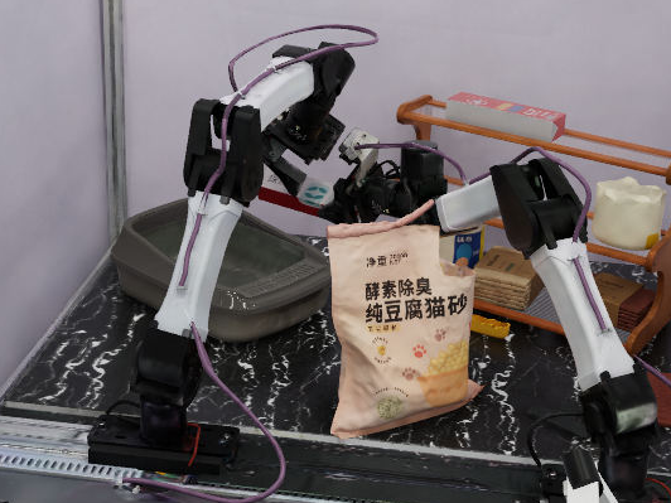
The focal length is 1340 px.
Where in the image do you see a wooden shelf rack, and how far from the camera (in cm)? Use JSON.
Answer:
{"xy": [420, 109], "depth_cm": 233.0}

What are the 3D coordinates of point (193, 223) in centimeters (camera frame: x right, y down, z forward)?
(-19.0, -3.7, 179.9)

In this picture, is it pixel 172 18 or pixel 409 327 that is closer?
pixel 409 327

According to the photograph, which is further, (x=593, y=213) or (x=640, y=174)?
(x=640, y=174)

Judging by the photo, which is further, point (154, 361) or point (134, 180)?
point (134, 180)

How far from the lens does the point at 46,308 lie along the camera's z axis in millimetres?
2259

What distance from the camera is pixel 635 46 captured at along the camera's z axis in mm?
2343

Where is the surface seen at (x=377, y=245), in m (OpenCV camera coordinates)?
(0.058, -0.009, 1.860)

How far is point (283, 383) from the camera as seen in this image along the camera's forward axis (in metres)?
2.020

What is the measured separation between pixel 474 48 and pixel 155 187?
0.662 m

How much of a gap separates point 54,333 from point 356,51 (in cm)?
74.0

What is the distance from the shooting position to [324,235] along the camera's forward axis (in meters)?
2.558

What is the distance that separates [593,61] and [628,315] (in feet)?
1.568

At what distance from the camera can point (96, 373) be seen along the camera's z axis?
2.028 metres

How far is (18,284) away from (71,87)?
1.236ft

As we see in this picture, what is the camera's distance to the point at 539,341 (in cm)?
218.0

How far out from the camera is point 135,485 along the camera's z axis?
1755 millimetres

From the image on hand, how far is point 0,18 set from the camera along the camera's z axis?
195.4cm
